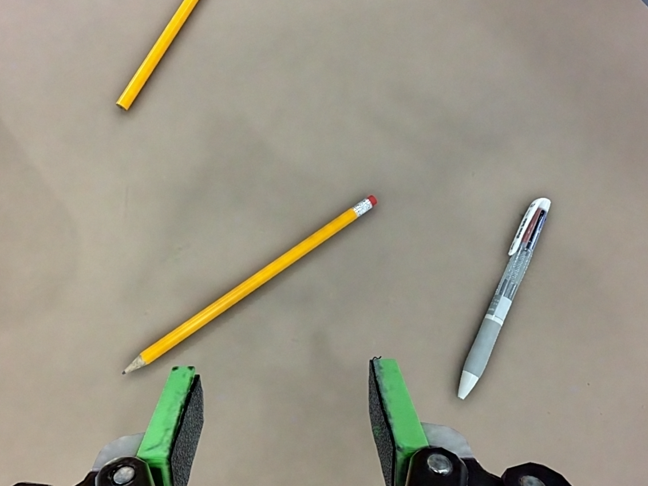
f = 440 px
Q1. You're trying to reach the yellow pencil seen at (146, 71). Move left or right?
a. right
b. left
A1. b. left

Q2. Find the left/right offset of the yellow writing utensil seen at (200, 319) relative to the tips of the gripper.
a. left: 5 cm
b. right: 5 cm
A2. a. left: 5 cm

Q3. Quick one: gripper-relative move to pixel (2, 459), all three components?
a. right: 15 cm / down: 9 cm / forward: 6 cm
b. left: 15 cm / up: 9 cm / forward: 6 cm
c. right: 15 cm / up: 9 cm / forward: 6 cm
d. left: 15 cm / down: 9 cm / forward: 6 cm
A3. d. left: 15 cm / down: 9 cm / forward: 6 cm

